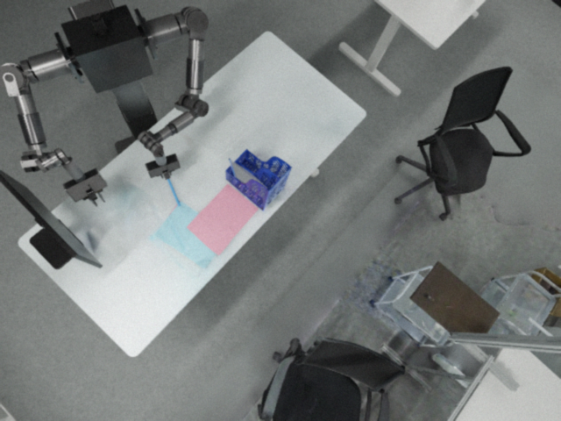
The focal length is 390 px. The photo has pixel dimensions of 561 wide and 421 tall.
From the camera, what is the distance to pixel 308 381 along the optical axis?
204.5cm

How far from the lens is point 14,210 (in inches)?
103.06

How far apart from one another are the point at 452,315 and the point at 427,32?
1758 millimetres

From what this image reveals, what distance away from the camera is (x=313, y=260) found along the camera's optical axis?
9.077ft

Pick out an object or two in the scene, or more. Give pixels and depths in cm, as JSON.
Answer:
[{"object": "chair", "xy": [455, 154], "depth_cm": 253.5}, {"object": "pink sheet", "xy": [220, 217], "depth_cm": 199.5}, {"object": "light blue sheet", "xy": [179, 223], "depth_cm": 196.3}, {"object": "trolley", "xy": [404, 308], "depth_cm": 241.9}, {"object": "blue document holder", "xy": [272, 190], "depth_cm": 180.5}]

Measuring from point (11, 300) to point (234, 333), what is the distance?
142.7cm

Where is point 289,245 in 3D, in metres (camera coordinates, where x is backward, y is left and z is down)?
(-2.778, -0.066, 0.248)

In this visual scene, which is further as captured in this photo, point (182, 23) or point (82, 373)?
point (82, 373)

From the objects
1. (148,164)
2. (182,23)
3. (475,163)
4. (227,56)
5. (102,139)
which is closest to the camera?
(182,23)

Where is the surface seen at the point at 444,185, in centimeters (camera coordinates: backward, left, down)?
(-246.5, -104.4, -15.9)

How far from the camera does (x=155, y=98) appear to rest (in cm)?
297.1

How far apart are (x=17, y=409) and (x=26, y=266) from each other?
2.798ft

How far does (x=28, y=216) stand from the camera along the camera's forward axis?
2619mm

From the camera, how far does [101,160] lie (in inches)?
109.64

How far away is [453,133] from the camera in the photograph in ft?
8.460

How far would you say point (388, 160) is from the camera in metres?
3.061

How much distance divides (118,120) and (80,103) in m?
0.316

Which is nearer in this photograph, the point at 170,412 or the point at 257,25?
the point at 170,412
